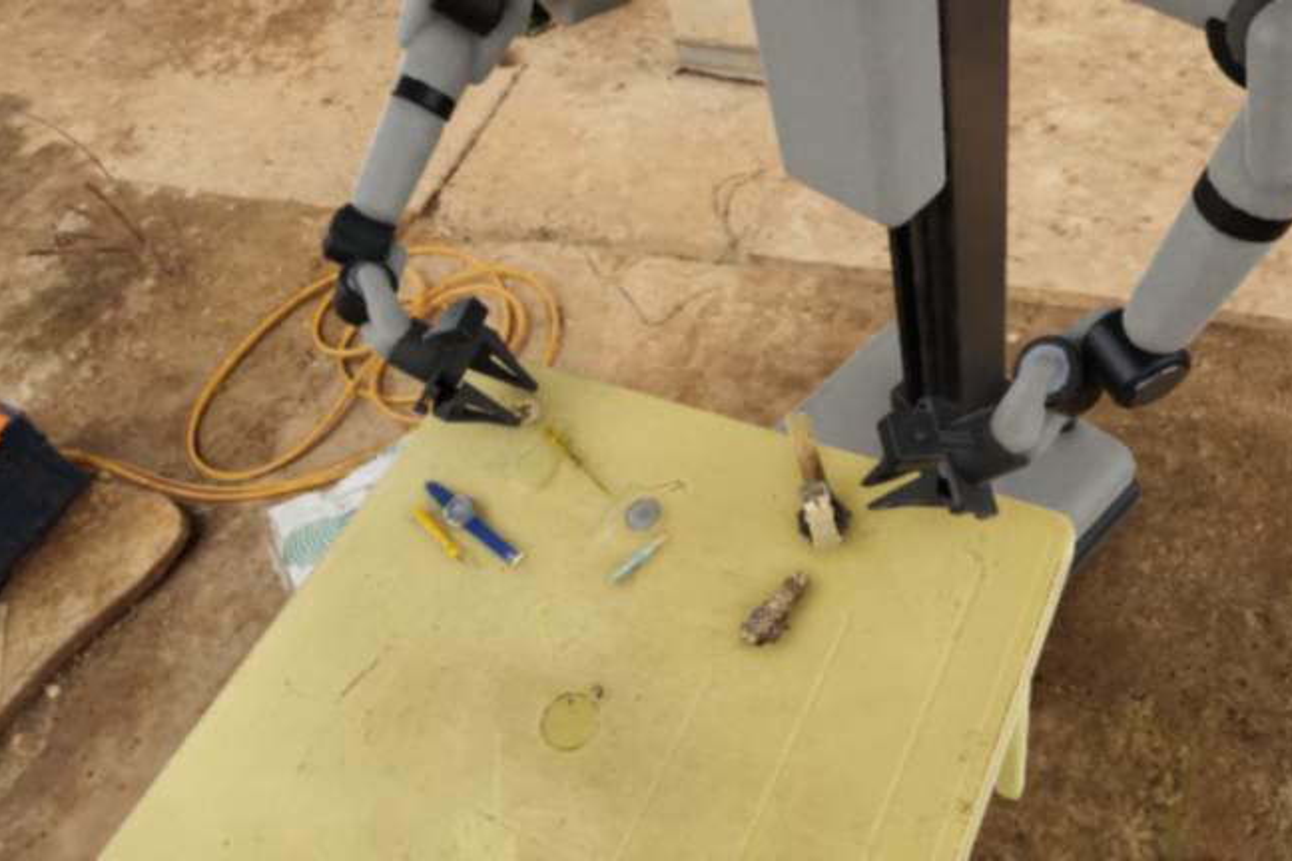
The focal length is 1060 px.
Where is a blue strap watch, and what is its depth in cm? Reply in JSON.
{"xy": [467, 509], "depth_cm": 105.4}
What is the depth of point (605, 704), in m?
0.91
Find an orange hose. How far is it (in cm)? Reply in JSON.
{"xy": [140, 481], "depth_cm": 212.0}
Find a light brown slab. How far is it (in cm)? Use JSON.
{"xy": [72, 576], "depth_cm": 198.6}
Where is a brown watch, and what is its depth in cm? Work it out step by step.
Location: (762, 624)
Opposite edges: (747, 643), (811, 580)
Apparent span = sqrt((811 - 747)^2 + (643 - 580)^2) = 90 px
Actual span: about 8.0 cm
Distance from the camera = focal length * actual span / apparent span = 1060 * 8.0 / 90 = 94.2 cm
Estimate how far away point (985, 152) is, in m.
1.16
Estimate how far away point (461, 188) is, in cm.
243.1
